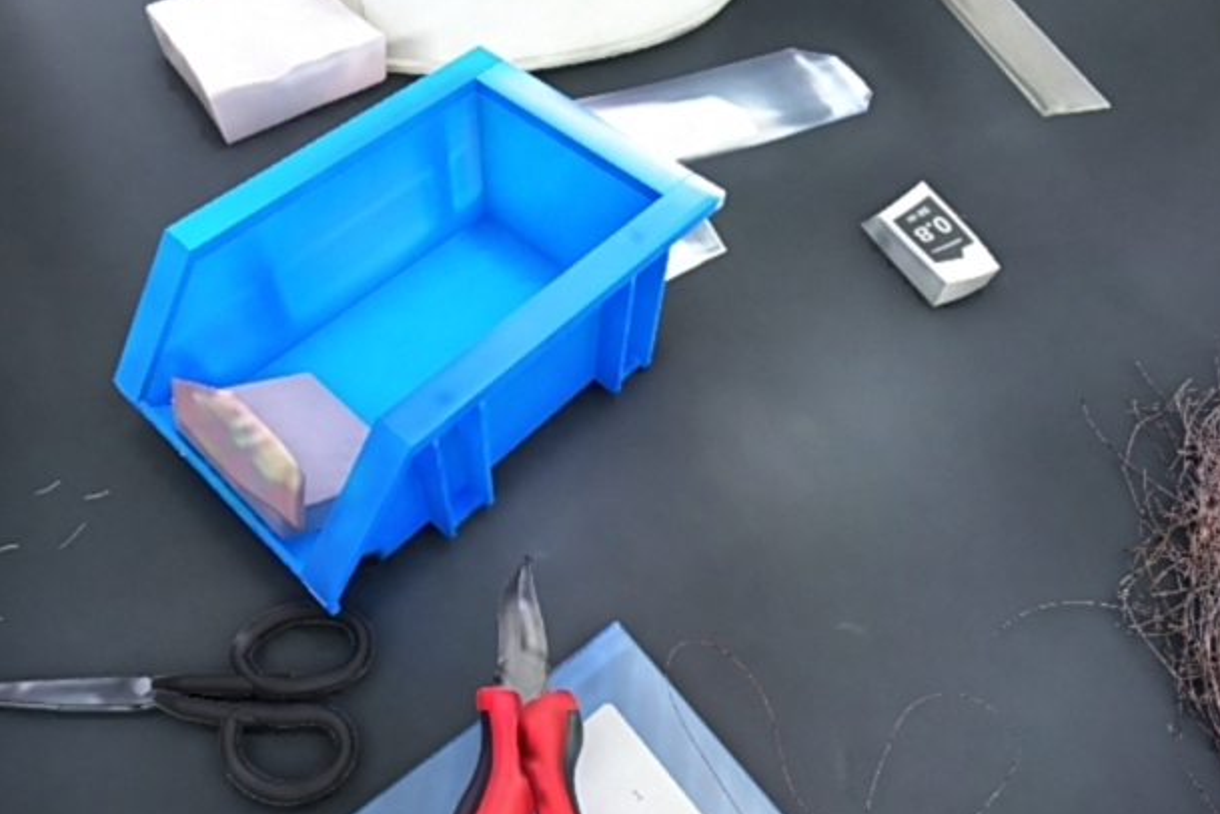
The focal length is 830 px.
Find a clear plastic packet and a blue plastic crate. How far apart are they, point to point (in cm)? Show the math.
Clear plastic packet: at (728, 107), depth ≈ 43.3 cm
Blue plastic crate: at (455, 241), depth ≈ 37.9 cm
Offset in the image plane ≈ 16.0 cm
Depth offset = 43.3 − 37.9 = 5.4 cm
Straight-line distance = √(offset in the image plane² + depth offset²) = √(16.0² + 5.4²) = 16.9 cm
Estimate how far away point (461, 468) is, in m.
0.301
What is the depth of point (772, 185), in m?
0.406
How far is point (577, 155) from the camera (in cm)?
31.3
